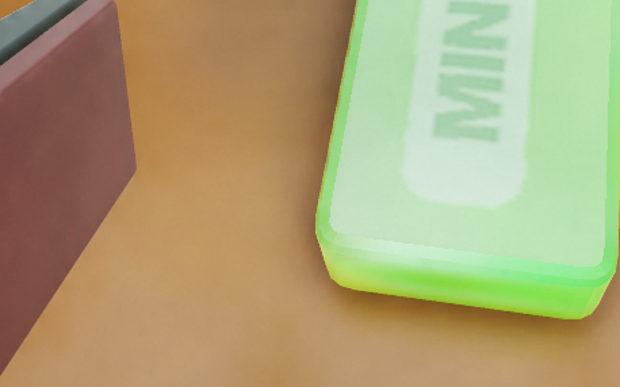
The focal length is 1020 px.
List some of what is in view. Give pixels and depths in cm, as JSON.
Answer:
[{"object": "green mint box", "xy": [508, 69], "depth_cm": 16.6}]

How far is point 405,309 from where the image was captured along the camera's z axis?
0.581 ft

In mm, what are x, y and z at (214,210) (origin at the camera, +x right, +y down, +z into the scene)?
(-17, 3, 188)

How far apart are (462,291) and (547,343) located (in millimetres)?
19

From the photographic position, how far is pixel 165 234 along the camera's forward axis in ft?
0.615

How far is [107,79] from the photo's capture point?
11.4 centimetres

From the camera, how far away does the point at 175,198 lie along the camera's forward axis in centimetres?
19.0

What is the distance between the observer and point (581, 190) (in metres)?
0.157

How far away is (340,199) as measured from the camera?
0.161 m

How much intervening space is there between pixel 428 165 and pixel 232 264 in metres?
0.043

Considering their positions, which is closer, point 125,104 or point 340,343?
point 125,104

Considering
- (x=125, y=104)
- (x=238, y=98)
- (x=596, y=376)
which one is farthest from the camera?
(x=238, y=98)

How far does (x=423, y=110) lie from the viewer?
0.165 meters

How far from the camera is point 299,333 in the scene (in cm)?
17.8

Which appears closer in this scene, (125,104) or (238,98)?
(125,104)

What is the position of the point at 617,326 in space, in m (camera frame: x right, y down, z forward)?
(0.052, 0.023, 0.172)
